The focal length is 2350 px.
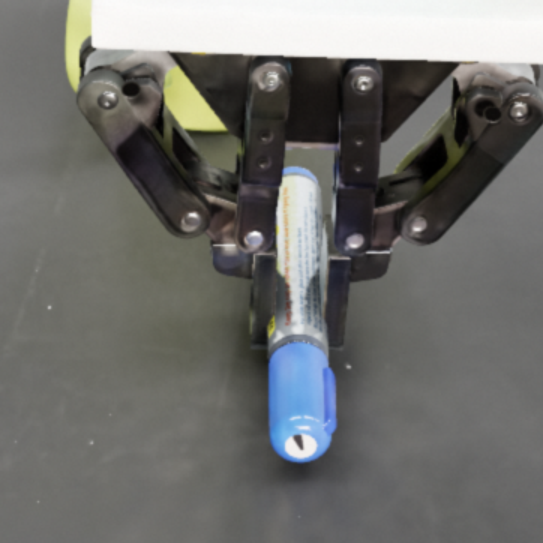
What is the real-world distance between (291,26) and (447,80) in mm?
318

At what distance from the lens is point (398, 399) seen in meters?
0.702

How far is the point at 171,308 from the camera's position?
0.733 metres

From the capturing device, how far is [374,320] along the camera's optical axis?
73.3 centimetres

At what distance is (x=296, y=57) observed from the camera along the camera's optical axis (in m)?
0.646

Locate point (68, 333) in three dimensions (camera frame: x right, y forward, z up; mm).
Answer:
(-62, 721, -19)

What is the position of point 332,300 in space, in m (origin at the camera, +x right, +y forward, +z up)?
(0.018, 0.699, -0.009)

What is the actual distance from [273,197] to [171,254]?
0.091 meters

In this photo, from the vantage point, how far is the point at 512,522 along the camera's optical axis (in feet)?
2.168

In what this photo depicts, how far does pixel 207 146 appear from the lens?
0.806 metres

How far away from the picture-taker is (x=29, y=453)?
26.60 inches

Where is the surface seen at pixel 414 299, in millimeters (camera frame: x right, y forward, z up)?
(45, 742, -9)

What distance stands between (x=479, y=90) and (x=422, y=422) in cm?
10.4

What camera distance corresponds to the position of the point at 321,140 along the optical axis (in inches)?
26.12

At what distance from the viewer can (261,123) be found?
652 millimetres
